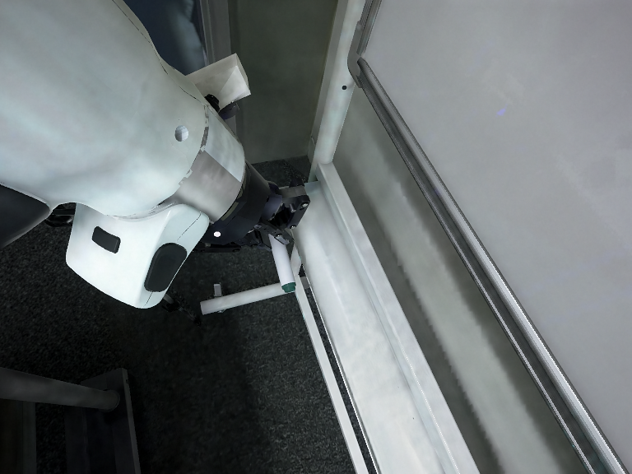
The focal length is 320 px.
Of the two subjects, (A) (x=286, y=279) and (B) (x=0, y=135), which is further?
(A) (x=286, y=279)

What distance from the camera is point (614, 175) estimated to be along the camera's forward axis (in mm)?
145

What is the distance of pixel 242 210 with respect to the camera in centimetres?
23.3

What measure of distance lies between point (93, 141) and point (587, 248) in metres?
0.224

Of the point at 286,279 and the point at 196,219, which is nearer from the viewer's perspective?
the point at 196,219

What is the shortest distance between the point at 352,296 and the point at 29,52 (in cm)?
39.3

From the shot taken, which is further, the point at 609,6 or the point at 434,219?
the point at 434,219

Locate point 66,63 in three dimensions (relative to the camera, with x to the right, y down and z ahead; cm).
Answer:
(-7.7, -5.3, 10.0)

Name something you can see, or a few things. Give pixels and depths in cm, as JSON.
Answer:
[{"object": "green marker", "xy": [286, 285], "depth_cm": 36.1}]

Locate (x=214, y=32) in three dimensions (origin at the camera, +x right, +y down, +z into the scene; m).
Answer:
(-0.364, -0.732, 1.162)

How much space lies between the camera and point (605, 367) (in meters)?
0.165

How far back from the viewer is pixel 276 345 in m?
1.025

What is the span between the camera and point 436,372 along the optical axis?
87.1 cm

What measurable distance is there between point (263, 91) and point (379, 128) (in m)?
0.449

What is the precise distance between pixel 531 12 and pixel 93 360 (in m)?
1.160

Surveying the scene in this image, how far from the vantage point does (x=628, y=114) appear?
136mm

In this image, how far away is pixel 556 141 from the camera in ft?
0.539

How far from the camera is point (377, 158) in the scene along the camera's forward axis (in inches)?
35.70
